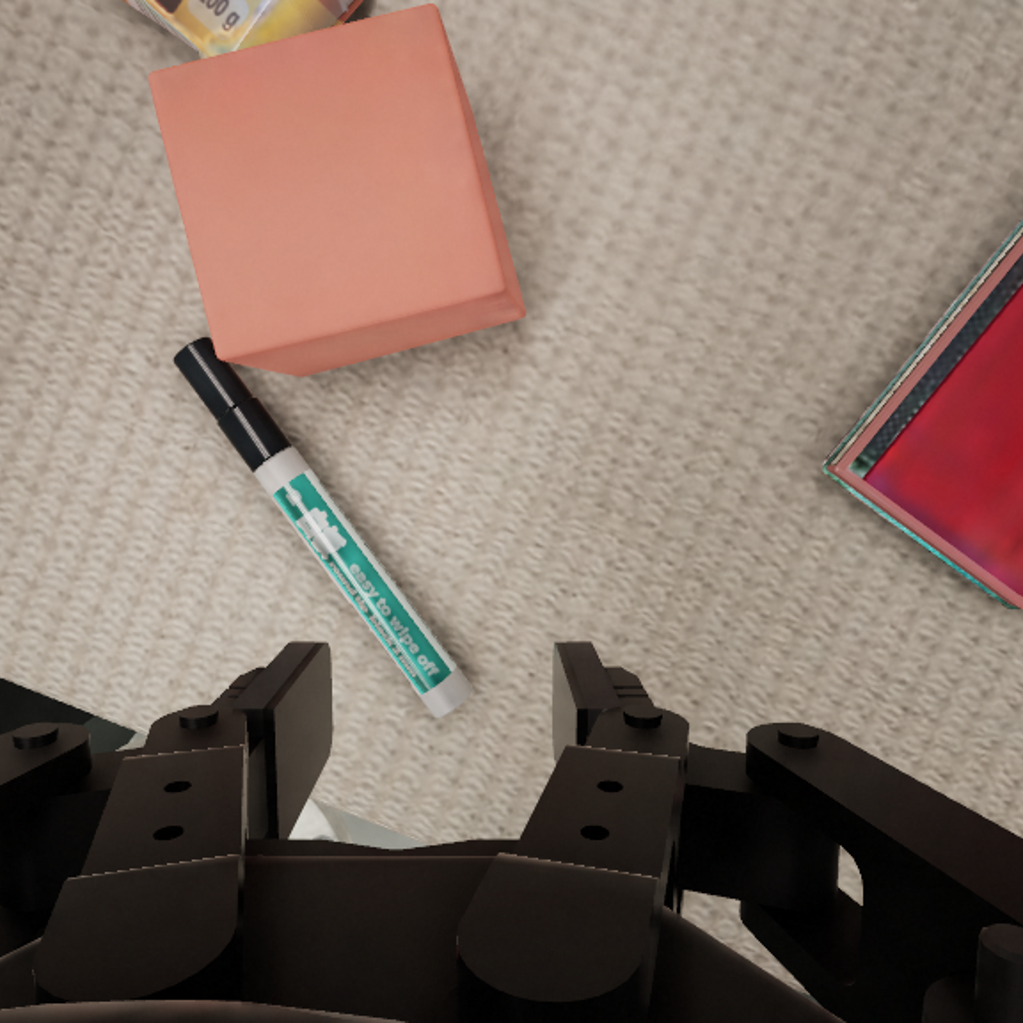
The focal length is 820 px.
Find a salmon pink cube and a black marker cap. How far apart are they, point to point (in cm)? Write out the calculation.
Salmon pink cube: pixel (377, 182), depth ≈ 20.3 cm
Black marker cap: pixel (240, 428), depth ≈ 26.4 cm
Difference across the image ≈ 7.6 cm
Depth difference = 26.4 − 20.3 = 6.1 cm
Distance = √(difference across the image² + depth difference²) = √(7.6² + 6.1²) = 9.7 cm
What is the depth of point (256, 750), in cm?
11.3
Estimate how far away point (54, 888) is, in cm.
10.0
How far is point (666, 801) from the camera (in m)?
0.076
